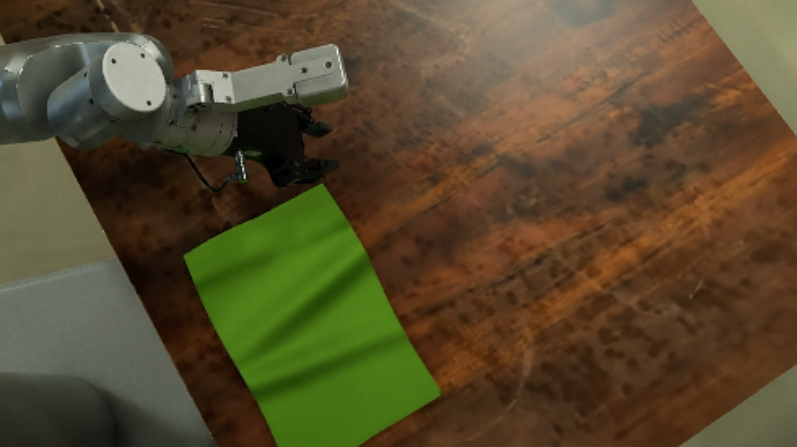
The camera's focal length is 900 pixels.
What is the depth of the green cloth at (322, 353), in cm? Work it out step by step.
Actual size ≈ 24.9 cm
Endpoints: (250, 221), (368, 438)
Apparent size = √((368 - 250)² + (438 - 221)²) = 247 px
Distance from the camera = focal length · actual size / apparent size = 900 · 24.9 / 247 = 90.7 cm
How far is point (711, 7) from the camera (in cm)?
186.7
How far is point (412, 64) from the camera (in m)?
1.023
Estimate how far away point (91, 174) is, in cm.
97.2
